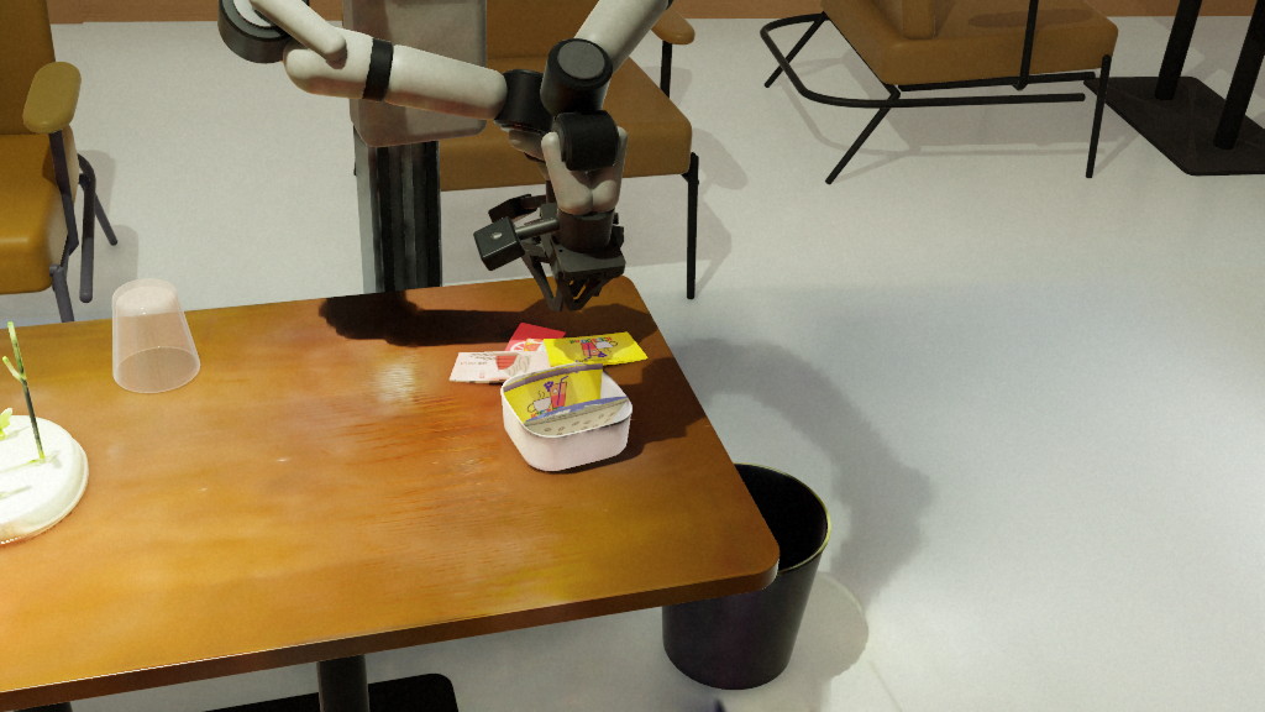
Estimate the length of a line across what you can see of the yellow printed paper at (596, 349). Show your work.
True size ≈ 11.5 cm
Opposite edges: (547, 354), (638, 346)
Size in the image = √((638 - 547)² + (354 - 346)²) = 91 px
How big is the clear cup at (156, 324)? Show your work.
True size ≈ 12.8 cm
Opposite edges: (156, 279), (156, 393)
Size in the image = 393 - 279 = 114 px
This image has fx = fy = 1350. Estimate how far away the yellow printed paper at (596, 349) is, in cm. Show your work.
Distance = focal length × true size / size in the image = 1350 × 11.5 / 91 = 170.6 cm
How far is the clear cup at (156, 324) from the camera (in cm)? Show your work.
Distance = focal length × true size / size in the image = 1350 × 12.8 / 114 = 151.6 cm
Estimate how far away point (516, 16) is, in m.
2.992
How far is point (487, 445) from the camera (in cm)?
147.6
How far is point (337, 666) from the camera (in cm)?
161.6
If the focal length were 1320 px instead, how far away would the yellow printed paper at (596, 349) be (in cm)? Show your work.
Distance = focal length × true size / size in the image = 1320 × 11.5 / 91 = 166.8 cm
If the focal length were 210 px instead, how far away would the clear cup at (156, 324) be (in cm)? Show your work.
Distance = focal length × true size / size in the image = 210 × 12.8 / 114 = 23.6 cm
